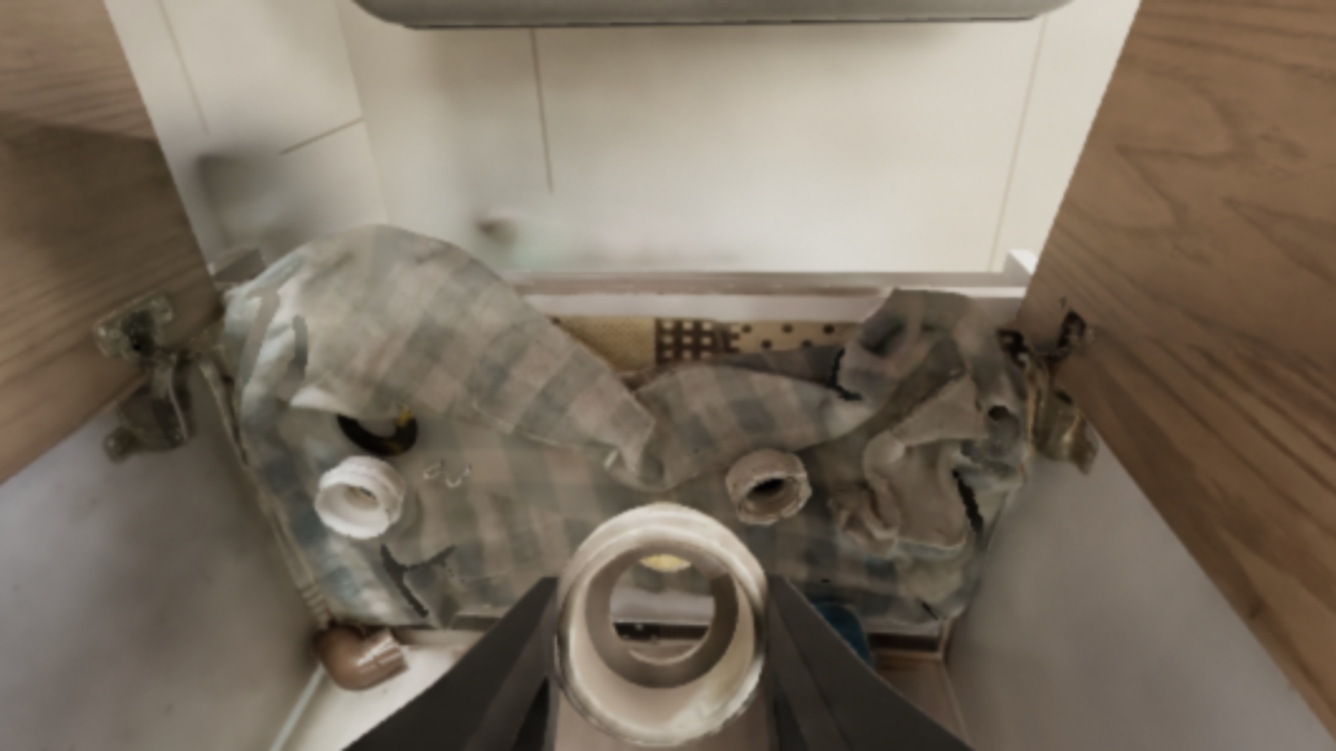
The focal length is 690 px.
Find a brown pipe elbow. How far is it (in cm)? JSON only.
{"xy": [356, 669], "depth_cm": 50.1}
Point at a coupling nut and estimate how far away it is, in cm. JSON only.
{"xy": [775, 467], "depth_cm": 40.3}
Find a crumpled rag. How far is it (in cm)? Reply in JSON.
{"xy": [893, 507], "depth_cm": 44.1}
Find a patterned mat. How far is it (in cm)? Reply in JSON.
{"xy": [618, 338], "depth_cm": 40.9}
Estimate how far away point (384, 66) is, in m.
0.62
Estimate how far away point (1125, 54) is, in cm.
30.7
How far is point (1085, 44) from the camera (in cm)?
58.3
